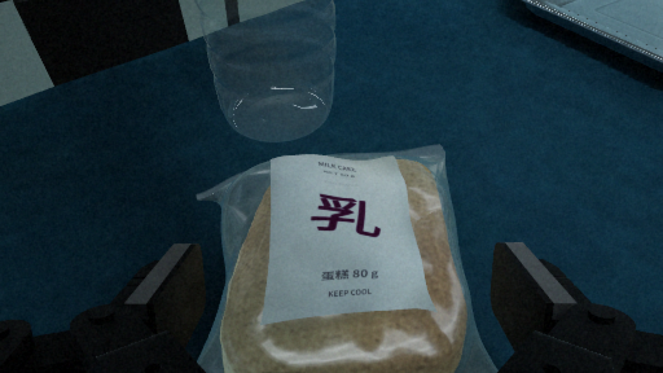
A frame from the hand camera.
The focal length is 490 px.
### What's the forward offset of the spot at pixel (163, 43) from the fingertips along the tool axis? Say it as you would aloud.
Three hundred ninety-seven millimetres.

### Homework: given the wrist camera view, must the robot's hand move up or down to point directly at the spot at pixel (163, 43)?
Up.

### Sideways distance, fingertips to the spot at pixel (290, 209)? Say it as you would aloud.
Eighteen millimetres to the left.

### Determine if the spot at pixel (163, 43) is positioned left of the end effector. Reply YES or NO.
YES.

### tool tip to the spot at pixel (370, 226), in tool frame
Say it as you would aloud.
Eight millimetres to the right, nine millimetres up and nine millimetres forward.

